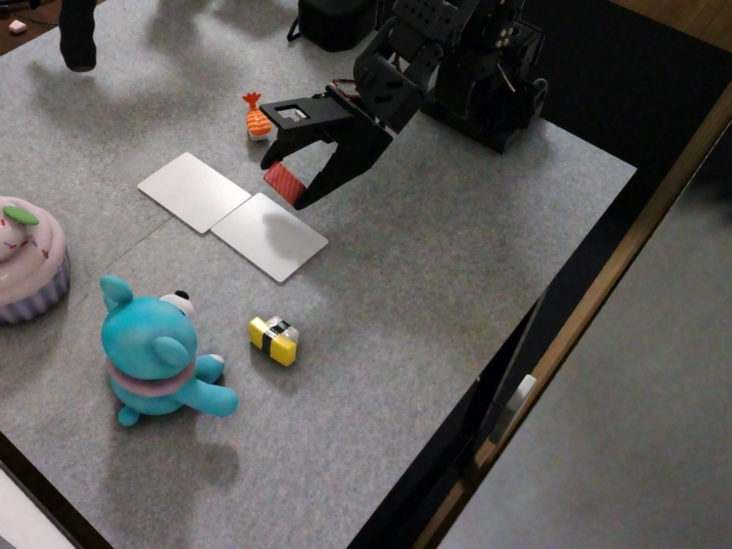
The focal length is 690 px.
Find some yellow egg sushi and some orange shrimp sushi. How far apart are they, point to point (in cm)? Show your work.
Yellow egg sushi: at (283, 348), depth ≈ 52.3 cm
Orange shrimp sushi: at (260, 128), depth ≈ 66.4 cm
Gap across the image ≈ 19.9 cm
Depth gap = 66.4 − 52.3 = 14.1 cm
Straight-line distance = √(gap across the image² + depth gap²) = √(19.9² + 14.1²) = 24.4 cm
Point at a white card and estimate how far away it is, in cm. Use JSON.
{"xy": [283, 236], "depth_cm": 61.3}
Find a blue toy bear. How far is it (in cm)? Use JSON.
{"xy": [140, 333], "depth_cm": 45.0}
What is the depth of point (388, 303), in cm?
58.1
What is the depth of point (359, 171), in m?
0.572
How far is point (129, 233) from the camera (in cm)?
60.8
